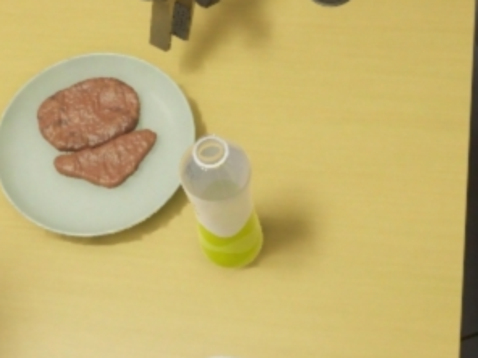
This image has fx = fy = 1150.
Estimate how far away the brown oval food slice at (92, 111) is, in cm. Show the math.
True size ≈ 11.3 cm
Endpoints: (42, 135), (136, 92)
Size in the image = sqrt((136 - 42)^2 + (135 - 92)^2) = 103 px
Depth = focal length * true size / size in the image = 1150 * 11.3 / 103 = 126.2 cm
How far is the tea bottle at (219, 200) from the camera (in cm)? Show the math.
True size ≈ 5.4 cm
Endpoints: (193, 209), (250, 192)
Size in the image = sqrt((250 - 193)^2 + (209 - 192)^2) = 59 px
Depth = focal length * true size / size in the image = 1150 * 5.4 / 59 = 105.3 cm
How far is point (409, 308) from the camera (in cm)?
111.1
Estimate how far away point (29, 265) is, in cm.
120.5
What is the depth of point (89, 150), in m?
1.228
